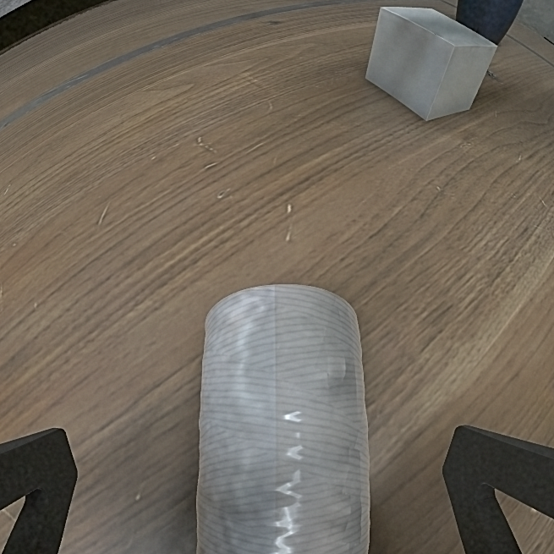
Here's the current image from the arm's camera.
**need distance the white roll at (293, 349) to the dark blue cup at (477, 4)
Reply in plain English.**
Roughly 52cm.

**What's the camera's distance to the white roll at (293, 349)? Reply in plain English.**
It's 9cm away.

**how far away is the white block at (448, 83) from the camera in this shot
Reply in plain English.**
21cm.

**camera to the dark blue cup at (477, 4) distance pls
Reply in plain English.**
Around 33cm.

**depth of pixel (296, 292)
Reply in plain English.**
10cm from the camera.

